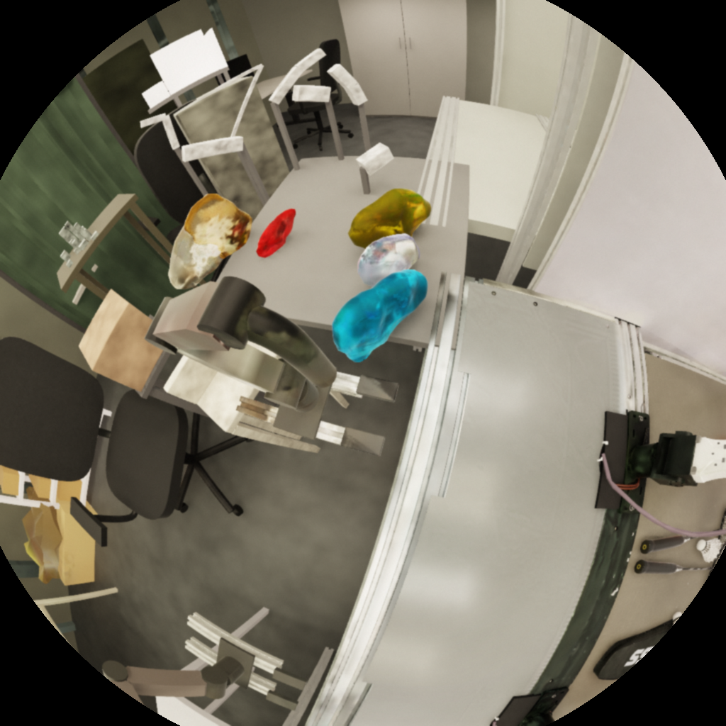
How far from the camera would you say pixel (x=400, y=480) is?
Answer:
It's about 407 millimetres away.
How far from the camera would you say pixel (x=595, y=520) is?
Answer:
It's about 318 millimetres away.
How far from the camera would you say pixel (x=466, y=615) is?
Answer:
It's about 302 millimetres away.
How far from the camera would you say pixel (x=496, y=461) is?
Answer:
It's about 394 millimetres away.
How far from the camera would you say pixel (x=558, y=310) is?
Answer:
It's about 468 millimetres away.
